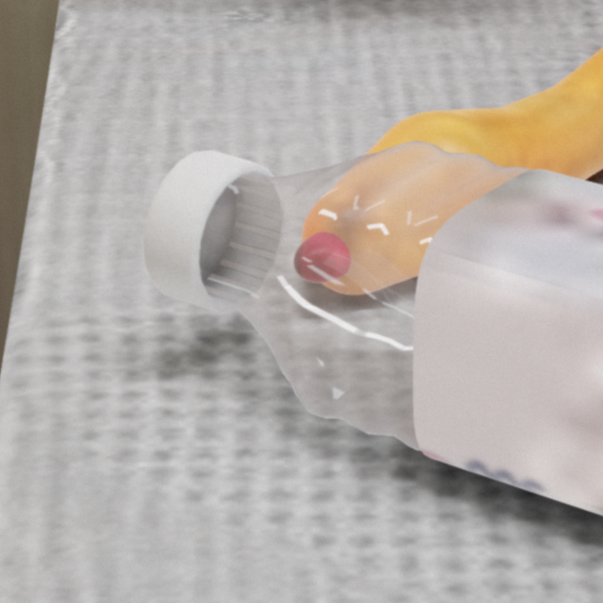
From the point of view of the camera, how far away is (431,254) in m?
0.538

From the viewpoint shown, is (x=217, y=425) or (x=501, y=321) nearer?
(x=501, y=321)

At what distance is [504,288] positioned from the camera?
0.529 metres

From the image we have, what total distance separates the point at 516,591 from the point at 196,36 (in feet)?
0.915

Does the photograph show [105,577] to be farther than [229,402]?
No

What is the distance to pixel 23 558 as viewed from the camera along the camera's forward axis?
0.535 m

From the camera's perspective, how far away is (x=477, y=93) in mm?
732

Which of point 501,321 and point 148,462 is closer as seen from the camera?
point 501,321

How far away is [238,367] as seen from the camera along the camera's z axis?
60.1 centimetres

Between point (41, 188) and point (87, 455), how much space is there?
13.0cm

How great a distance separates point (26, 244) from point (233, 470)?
11.5 cm

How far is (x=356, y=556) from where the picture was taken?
1.754 feet

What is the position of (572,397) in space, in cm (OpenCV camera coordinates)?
(4.6, 1.6, 52.6)

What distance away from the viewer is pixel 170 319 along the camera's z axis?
2.037 feet

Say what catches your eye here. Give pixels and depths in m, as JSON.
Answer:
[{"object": "clear bottle", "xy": [405, 332], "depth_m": 0.544}]

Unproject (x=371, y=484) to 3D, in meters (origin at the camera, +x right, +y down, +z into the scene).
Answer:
(0.013, 0.033, 0.558)

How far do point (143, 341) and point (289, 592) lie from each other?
0.102m

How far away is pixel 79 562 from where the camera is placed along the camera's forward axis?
533mm
